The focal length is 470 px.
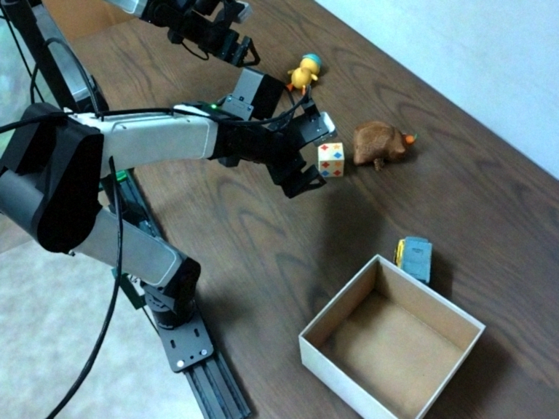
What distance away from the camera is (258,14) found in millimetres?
1432

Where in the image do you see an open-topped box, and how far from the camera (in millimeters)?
[375,320], 772 millimeters

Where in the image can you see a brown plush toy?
[369, 139]

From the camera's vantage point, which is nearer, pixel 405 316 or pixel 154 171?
pixel 405 316

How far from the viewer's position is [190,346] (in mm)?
734

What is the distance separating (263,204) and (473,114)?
0.522m

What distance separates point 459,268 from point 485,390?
0.689 ft

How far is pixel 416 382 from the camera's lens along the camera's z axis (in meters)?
0.705

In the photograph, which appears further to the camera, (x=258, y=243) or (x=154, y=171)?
(x=154, y=171)

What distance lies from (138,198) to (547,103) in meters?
0.813

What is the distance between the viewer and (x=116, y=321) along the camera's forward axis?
1.637 m

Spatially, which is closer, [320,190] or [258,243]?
[258,243]

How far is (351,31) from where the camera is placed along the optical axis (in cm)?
133.0

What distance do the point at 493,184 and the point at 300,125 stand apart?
0.447m

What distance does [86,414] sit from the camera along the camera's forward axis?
56.82 inches

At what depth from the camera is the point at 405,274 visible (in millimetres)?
710

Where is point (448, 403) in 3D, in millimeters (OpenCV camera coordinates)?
(245, 282, 684)

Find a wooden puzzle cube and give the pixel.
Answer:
(334, 168)

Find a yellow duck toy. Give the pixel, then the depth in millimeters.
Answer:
[309, 65], 1177 millimeters

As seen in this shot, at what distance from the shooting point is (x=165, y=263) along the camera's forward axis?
0.641 m

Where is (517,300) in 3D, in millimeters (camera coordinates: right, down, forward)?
(393, 150, 778)
